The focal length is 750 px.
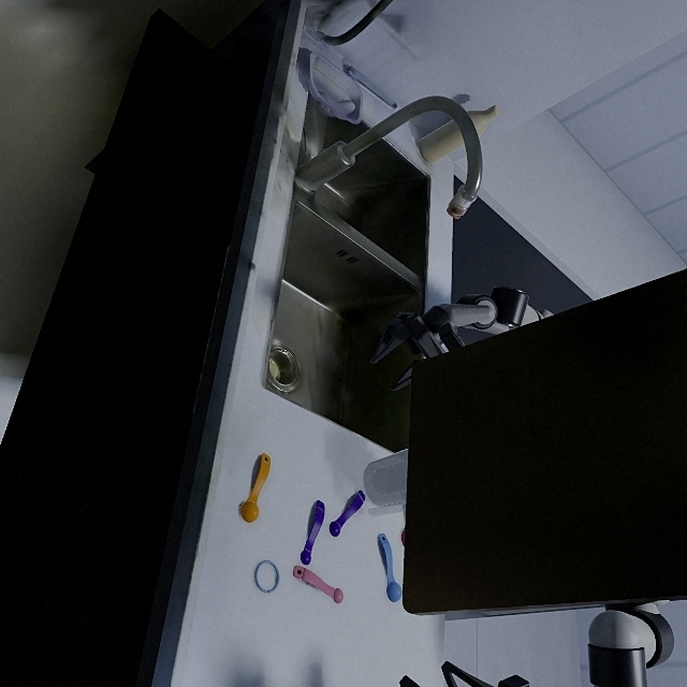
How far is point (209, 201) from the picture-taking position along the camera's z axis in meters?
2.083

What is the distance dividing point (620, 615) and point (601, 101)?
1771mm

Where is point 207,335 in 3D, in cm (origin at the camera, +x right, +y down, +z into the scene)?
(-38.8, -2.3, 213.9)

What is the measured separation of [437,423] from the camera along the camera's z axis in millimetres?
793

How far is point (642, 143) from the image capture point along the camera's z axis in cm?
256.3

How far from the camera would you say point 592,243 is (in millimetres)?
2388

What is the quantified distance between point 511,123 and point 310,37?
51.2cm

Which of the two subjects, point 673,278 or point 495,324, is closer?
point 673,278

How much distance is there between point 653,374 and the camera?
63.2cm

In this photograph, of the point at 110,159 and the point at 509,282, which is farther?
the point at 509,282

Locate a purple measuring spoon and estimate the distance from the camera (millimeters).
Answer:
(305,558), 1114 millimeters

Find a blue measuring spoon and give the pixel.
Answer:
[397, 593]

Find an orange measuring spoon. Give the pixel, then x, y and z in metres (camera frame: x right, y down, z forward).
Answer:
(250, 507), at (-0.132, 0.232, 1.061)

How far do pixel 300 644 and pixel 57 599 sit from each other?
2.572 ft

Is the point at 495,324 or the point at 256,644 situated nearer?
the point at 256,644

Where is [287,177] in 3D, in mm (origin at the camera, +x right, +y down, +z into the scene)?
(-103, -304, 1372)

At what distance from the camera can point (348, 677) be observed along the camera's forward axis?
1.111 meters

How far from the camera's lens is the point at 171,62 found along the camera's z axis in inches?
93.63

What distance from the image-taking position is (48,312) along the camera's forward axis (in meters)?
1.841

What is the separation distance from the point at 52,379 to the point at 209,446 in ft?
2.932
